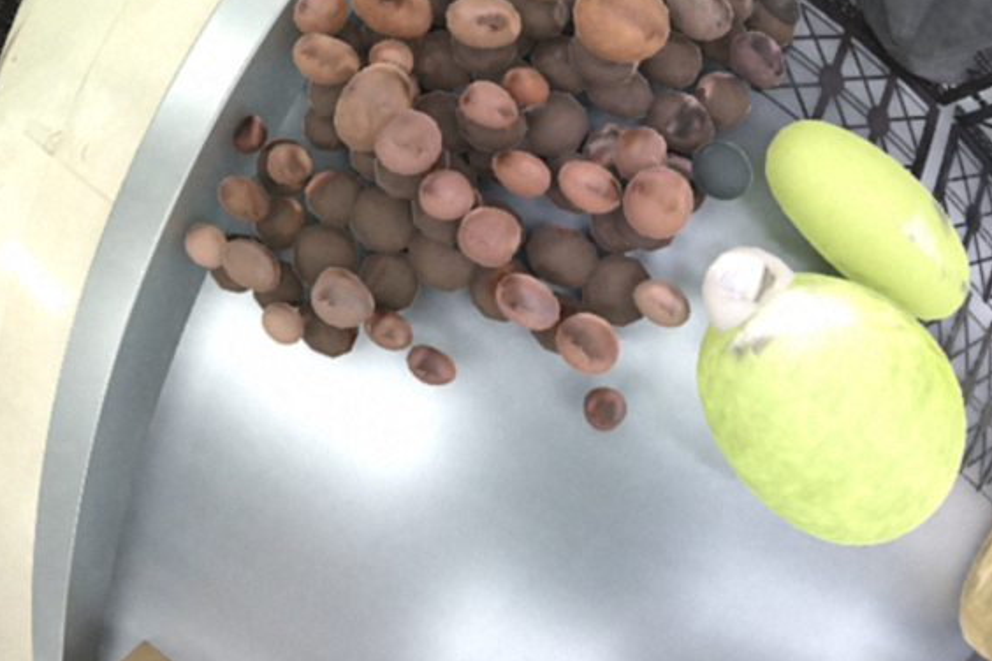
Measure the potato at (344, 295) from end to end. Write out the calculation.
Real span ≈ 2.5 cm
Endpoints: (322, 318), (360, 280)
Apparent span = √((360 - 322)² + (318 - 280)²) = 54 px
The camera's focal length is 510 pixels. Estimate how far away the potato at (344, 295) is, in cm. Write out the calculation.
Depth = focal length × real span / apparent span = 510 × 2.5 / 54 = 23.6 cm
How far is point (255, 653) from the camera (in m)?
0.31
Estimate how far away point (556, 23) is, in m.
0.22
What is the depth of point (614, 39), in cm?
18.8
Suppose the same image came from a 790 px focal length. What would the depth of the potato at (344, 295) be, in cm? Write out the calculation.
Depth = focal length × real span / apparent span = 790 × 2.5 / 54 = 36.6 cm
